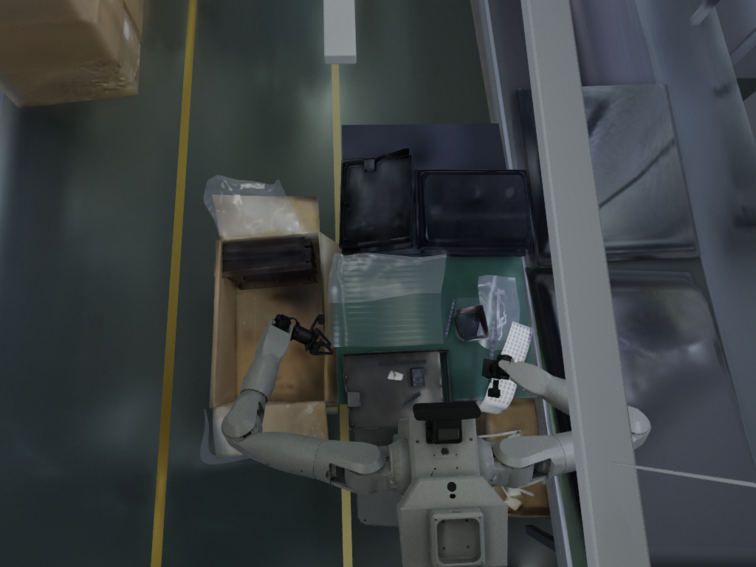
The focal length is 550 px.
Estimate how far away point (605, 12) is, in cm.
272.0
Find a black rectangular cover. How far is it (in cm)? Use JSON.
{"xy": [451, 211], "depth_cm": 224.4}
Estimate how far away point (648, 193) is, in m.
2.36
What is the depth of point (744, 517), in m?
2.03
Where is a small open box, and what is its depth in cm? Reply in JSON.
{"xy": [464, 323], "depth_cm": 229.6}
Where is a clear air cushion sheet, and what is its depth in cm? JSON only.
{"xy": [380, 307], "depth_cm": 229.8}
